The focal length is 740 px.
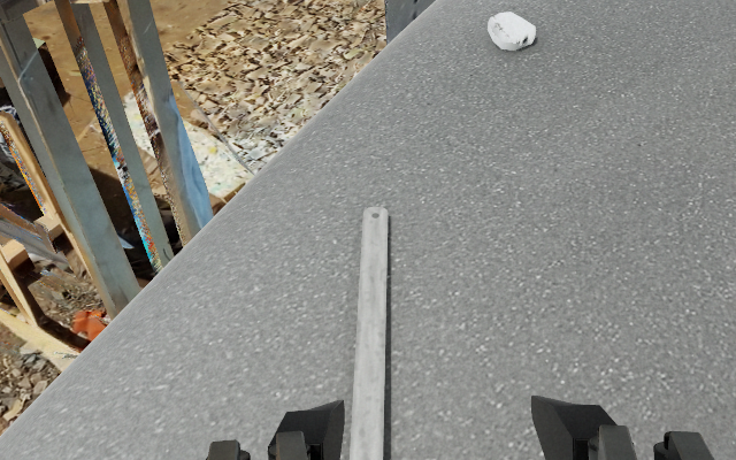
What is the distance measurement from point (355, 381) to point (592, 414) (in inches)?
6.05

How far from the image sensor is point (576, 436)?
0.17 meters

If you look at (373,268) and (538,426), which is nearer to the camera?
(538,426)

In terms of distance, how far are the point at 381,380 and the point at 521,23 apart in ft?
0.98

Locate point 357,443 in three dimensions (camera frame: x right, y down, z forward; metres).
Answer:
(-0.004, 0.086, 0.301)

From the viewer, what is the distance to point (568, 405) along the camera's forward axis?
0.19 m

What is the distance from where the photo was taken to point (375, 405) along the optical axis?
0.31m

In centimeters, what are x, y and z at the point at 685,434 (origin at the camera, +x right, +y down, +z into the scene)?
(6.1, 3.9, 14.3)

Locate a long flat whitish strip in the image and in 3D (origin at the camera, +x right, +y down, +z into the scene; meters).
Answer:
(375, 286), at (0.004, 0.028, 0.361)

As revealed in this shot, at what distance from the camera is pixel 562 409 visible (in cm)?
18.8

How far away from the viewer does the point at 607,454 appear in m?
0.14

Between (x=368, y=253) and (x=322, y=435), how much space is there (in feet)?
0.68

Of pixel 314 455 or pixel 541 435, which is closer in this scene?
pixel 314 455

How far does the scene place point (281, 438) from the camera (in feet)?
0.49

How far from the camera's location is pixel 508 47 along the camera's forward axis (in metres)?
0.51

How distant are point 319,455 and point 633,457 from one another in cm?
6.9

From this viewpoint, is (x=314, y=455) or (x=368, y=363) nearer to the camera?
(x=314, y=455)

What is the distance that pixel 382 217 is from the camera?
396 millimetres
